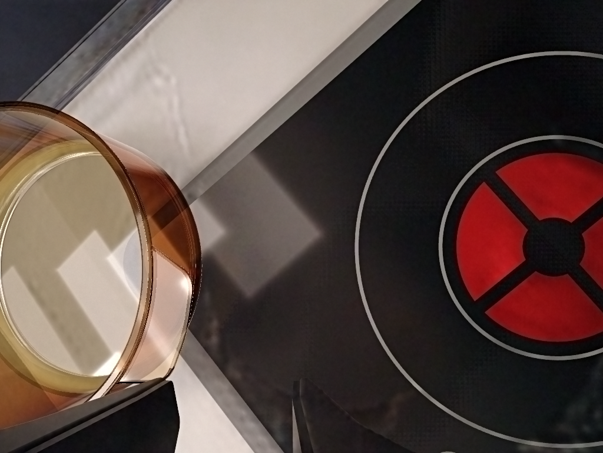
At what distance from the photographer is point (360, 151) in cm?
16.9

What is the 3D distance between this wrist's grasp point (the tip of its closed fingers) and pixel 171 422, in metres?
0.011

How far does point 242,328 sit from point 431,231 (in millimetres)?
62

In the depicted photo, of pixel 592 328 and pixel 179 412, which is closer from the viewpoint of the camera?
pixel 592 328

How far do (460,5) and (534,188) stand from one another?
5.6 cm

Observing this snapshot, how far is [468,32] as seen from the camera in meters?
0.165

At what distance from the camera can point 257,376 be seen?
17.3cm

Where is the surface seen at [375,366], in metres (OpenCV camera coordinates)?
(0.021, 0.040, 0.167)

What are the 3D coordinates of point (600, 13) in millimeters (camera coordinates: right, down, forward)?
(81, -58, 159)

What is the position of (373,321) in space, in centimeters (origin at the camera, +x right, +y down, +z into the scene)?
(2.1, 2.7, 16.7)

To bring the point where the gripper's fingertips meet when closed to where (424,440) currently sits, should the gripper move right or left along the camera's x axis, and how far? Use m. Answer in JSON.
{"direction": "right", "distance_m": 0.046}

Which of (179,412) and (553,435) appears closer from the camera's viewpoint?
(553,435)

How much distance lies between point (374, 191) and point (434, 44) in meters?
0.045

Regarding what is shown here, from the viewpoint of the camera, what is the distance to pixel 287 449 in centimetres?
17.1

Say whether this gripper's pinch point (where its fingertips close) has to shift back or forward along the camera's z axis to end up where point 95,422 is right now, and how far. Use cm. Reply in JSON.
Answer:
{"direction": "back", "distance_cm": 3.7}

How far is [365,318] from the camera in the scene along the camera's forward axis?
0.551 ft

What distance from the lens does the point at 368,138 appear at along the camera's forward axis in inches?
6.66

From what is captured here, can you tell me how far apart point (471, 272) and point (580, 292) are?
0.095 feet

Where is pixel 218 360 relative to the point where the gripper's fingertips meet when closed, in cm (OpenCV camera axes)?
(-1.4, 1.1, 7.6)

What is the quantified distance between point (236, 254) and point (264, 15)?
74 millimetres

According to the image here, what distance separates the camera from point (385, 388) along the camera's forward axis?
166 mm

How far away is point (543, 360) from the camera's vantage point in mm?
159

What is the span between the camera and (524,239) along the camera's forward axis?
6.33 inches
